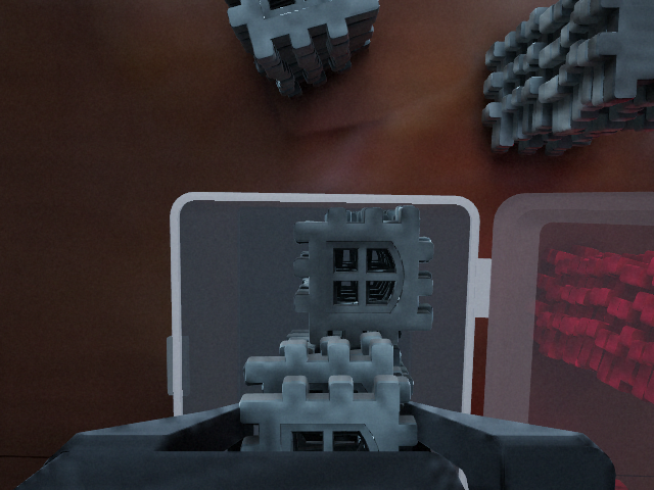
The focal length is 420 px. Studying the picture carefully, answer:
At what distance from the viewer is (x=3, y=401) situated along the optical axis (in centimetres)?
23.3

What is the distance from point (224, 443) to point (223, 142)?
154mm

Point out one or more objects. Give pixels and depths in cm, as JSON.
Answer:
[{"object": "grey grid block", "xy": [313, 407], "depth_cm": 12.6}, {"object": "grey tile", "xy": [330, 234], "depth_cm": 16.2}]

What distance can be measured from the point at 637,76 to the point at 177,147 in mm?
196

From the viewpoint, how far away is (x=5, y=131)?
0.219 metres

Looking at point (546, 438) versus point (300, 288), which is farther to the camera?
point (300, 288)

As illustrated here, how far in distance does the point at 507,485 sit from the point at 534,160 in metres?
0.185

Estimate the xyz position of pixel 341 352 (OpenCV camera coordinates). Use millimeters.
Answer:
(5, 35, 136)

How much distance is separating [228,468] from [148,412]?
192mm

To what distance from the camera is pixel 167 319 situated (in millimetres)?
228

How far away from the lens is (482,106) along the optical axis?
216 millimetres

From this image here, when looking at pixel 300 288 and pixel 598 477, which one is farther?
pixel 300 288

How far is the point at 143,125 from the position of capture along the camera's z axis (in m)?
0.219

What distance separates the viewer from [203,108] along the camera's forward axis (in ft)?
0.714

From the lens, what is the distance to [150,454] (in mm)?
71

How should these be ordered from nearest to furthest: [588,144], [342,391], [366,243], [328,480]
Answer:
[328,480] → [342,391] → [366,243] → [588,144]

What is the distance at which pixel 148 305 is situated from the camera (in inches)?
8.95

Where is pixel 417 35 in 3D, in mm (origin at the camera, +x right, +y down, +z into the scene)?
(46, -106, 213)
